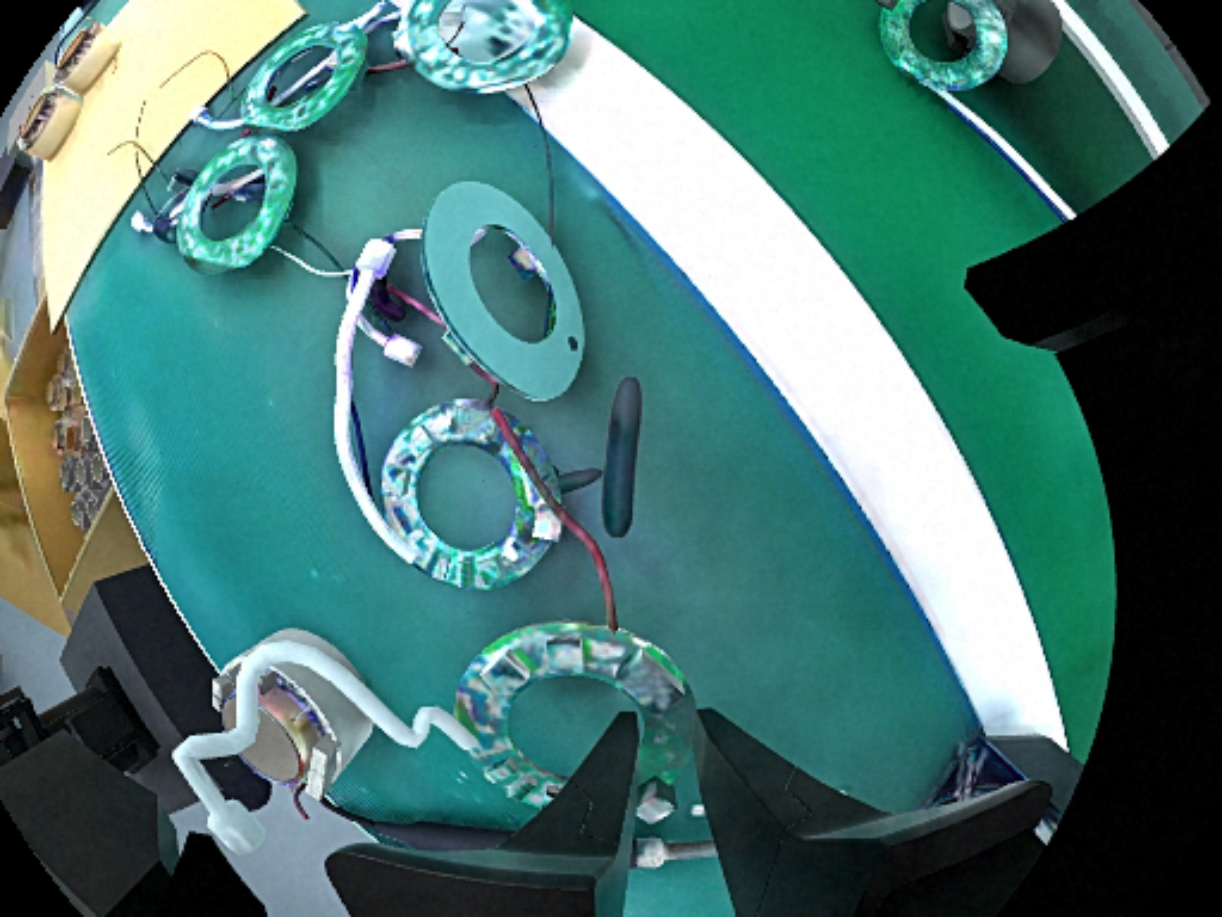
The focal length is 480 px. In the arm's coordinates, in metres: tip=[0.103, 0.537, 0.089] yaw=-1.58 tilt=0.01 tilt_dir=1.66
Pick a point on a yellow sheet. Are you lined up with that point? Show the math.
Yellow sheet: pixel (204, 96)
Going straight down, the gripper lands at: (649, 649)
Gap right in the image: about -0.215 m
Gap up in the image: about 0.243 m
Image right, in the arm's axes = (cos(yaw), sin(yaw)) = (cos(-1.58), sin(-1.58)) = (-0.009, -1.000)
Image up, in the arm's axes = (-sin(yaw), cos(yaw)) = (1.000, -0.009)
Move = gap right * image right + gap up * image up = -0.215 * (-0.009, -1.000) + 0.243 * (1.000, -0.009) = (0.245, 0.213) m
Goal = tip + move = (0.103, 0.537) + (0.245, 0.213) = (0.348, 0.750) m
Length of the move = sqrt(0.245^2 + 0.213^2) = 0.325 m
Lined up (within 0.02 m)? 0.325 >= 0.02, so no
